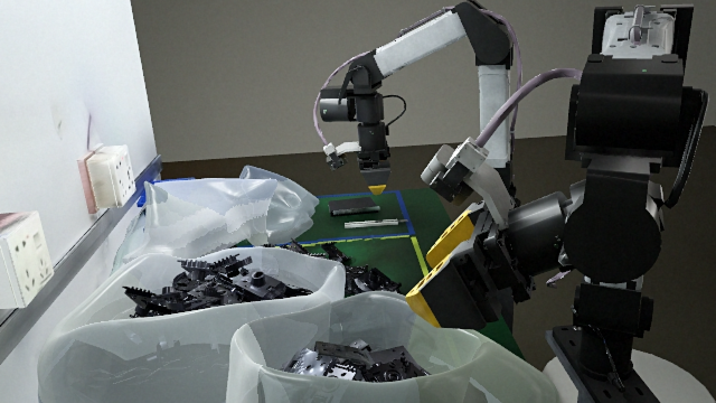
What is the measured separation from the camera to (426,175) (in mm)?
491

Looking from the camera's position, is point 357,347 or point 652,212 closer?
point 652,212

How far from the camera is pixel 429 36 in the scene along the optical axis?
111.5 centimetres

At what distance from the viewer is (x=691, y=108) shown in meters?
0.414

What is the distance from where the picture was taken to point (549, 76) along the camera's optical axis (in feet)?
1.539

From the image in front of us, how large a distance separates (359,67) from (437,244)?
65.9 cm

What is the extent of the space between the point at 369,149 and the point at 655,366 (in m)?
0.735

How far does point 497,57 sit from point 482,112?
0.110 meters

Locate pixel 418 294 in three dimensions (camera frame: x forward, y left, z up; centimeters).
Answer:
(47.7, -4.8, -7.4)

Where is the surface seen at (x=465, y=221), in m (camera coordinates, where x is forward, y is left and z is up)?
(0.549, -0.098, -0.018)

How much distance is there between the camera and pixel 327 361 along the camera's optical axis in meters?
0.587

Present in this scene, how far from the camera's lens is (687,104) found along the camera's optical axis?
0.414 meters

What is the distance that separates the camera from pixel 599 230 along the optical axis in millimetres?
376

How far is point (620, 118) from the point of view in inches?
16.61

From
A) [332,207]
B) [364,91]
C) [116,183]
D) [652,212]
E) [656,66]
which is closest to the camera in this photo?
[652,212]

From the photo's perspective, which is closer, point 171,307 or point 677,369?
point 171,307

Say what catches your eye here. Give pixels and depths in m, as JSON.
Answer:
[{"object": "flat plate", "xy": [354, 355], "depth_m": 0.592}, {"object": "white wall power socket", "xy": [111, 186], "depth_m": 0.991}]

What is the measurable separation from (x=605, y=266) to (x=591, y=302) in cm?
37.1
